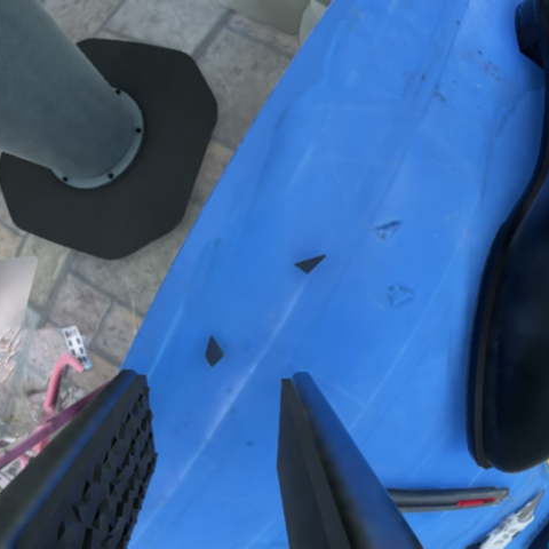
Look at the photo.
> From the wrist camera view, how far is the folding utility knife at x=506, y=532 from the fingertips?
25.9 centimeters
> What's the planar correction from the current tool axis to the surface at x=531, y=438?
right 12.0 centimeters / down 3.2 centimeters
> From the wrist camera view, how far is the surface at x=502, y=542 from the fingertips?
26.6 centimeters
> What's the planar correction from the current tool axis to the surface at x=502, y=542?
right 20.0 centimeters / down 17.0 centimeters
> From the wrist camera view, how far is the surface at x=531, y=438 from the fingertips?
12.5 centimeters
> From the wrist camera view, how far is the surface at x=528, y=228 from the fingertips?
14.1 centimeters
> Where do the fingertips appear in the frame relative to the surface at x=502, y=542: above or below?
above
